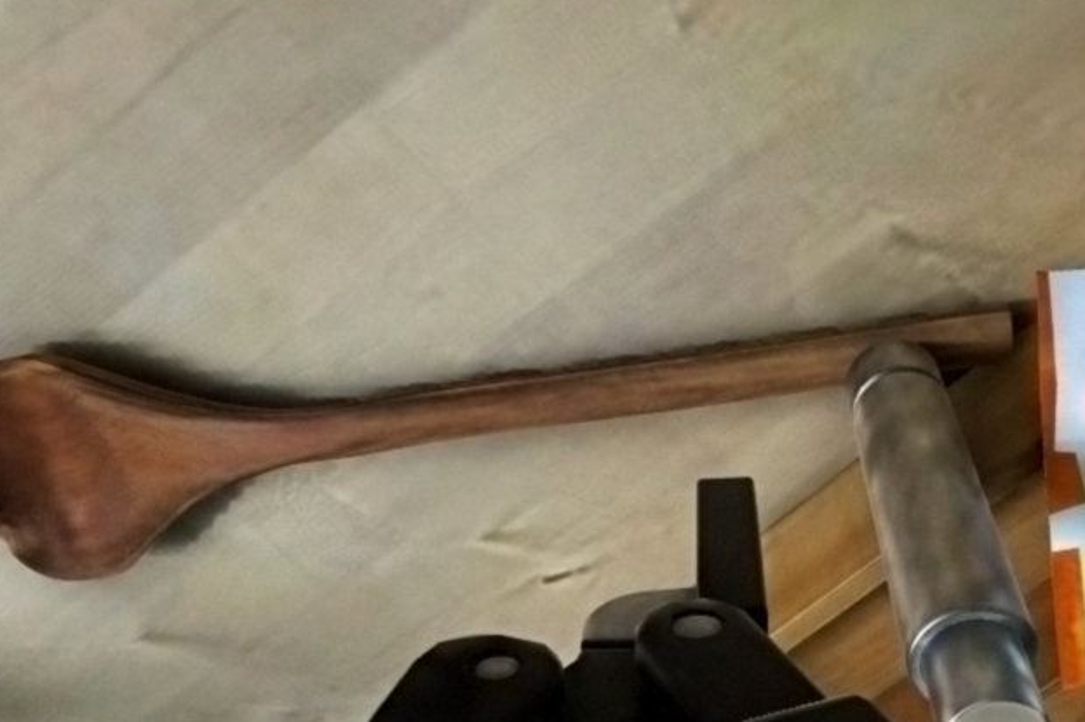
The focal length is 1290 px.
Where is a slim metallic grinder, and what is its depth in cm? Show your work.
Position in the image: (955, 608)
Edge pixels: (886, 579), (1001, 541)
Apparent size = sqrt((1001 - 886)^2 + (579 - 541)^2) = 121 px
True size: about 2.4 cm
Depth = focal length * true size / apparent size = 1290 * 2.4 / 121 = 25.6 cm
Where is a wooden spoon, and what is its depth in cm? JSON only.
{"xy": [100, 435], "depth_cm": 36.3}
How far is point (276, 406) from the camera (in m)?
0.365
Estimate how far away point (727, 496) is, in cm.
15.6
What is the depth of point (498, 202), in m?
0.335
